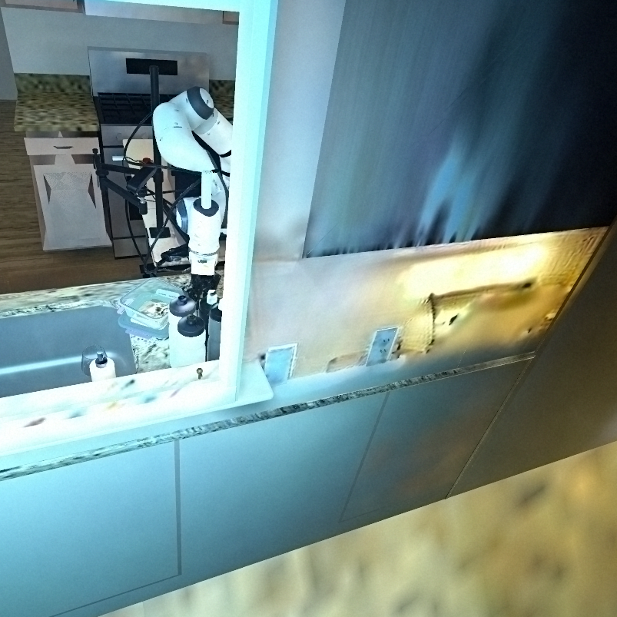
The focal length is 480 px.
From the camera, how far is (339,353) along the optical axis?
1.231 m

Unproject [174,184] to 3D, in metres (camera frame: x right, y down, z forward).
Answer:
(-0.615, -0.572, 2.186)

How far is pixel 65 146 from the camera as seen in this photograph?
104.53 inches

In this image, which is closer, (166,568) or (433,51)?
(433,51)

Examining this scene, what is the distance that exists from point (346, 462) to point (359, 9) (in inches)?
51.66

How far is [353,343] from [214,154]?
1340 mm

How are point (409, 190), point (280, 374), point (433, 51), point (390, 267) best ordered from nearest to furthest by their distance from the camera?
point (433, 51) < point (409, 190) < point (390, 267) < point (280, 374)

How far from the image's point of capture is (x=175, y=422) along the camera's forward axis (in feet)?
3.761

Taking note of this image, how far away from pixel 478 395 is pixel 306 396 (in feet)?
2.307

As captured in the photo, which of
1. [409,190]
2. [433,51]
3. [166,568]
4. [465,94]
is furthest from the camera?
[166,568]

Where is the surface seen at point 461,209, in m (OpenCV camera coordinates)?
(0.336, -0.218, 1.080)

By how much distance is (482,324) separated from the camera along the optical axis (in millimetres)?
1409

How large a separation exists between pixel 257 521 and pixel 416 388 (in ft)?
2.310

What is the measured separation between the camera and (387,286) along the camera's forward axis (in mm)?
1145

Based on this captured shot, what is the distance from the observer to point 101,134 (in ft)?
8.839

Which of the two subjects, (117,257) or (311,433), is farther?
(117,257)

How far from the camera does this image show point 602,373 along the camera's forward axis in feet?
6.500

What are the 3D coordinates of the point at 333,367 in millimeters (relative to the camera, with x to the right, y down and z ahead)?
(65, 154, 1259)

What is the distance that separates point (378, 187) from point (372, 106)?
16.3 cm

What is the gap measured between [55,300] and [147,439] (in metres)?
0.622

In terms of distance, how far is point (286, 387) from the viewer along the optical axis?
123.4 centimetres

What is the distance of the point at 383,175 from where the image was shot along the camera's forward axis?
36.88 inches
